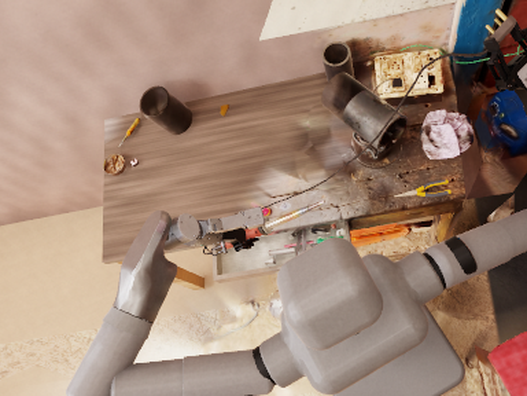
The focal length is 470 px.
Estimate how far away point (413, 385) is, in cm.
169.6
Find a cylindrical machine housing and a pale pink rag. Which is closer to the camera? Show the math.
Cylindrical machine housing: pixel (357, 96), depth ≈ 125.0 cm
Pale pink rag: pixel (446, 125), depth ≈ 142.7 cm
Comparison: 125.0 < 142.7
Closer to the camera: cylindrical machine housing
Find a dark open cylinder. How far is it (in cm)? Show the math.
Position in the image: (157, 109)
Opposite edges: (142, 94), (189, 126)
Apparent size = √((189 − 142)² + (126 − 94)²) = 57 px
True size ≈ 18.0 cm
Depth = focal length × true size / apparent size = 470 × 18.0 / 57 = 148.4 cm
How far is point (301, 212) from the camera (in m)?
1.12
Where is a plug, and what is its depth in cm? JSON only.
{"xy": [508, 25], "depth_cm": 65.4}
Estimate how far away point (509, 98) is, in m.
1.57
